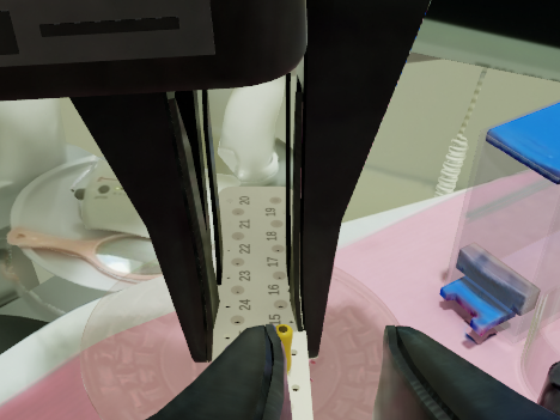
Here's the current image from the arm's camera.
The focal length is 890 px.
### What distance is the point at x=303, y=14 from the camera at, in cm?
8.9cm

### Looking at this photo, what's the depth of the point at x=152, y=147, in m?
0.156m

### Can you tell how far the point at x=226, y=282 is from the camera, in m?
0.191m

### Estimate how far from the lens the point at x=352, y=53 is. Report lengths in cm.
14.7cm

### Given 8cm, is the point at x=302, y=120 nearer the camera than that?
no

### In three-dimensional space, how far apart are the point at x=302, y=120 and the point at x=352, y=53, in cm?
1.6cm

